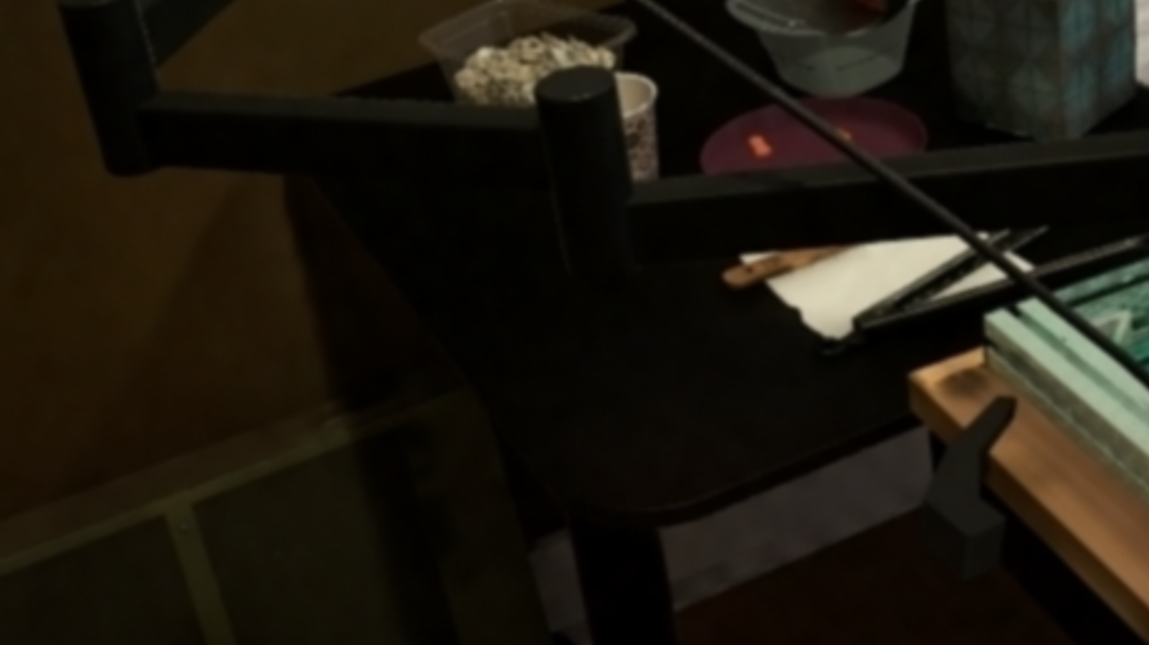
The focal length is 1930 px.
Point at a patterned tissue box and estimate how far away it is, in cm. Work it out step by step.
Position in the image: (1005, 48)
Endpoints: (947, 36), (1135, 36)
Size in the image = 1135 − 947 = 188 px
Real size ≈ 15.5 cm
Distance from the camera = focal length × real size / size in the image = 1930 × 15.5 / 188 = 159.1 cm
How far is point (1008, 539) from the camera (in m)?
1.137
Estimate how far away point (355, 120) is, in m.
0.766
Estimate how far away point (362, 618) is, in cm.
199.3
